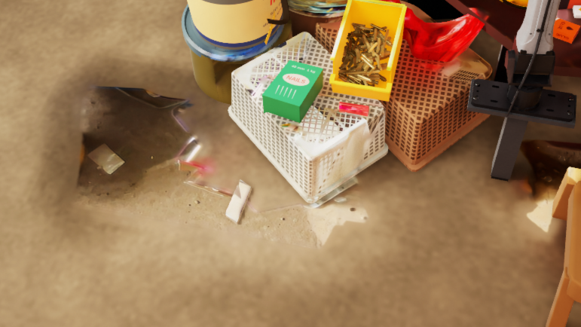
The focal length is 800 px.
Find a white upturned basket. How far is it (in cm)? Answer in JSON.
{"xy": [356, 139], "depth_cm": 186.3}
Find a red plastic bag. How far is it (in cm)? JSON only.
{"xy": [450, 38], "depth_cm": 189.1}
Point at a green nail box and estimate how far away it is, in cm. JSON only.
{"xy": [288, 99], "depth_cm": 183.8}
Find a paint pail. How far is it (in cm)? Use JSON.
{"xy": [242, 7], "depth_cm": 188.4}
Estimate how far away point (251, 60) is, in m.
2.019
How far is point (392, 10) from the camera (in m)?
1.916
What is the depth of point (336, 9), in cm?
200.0
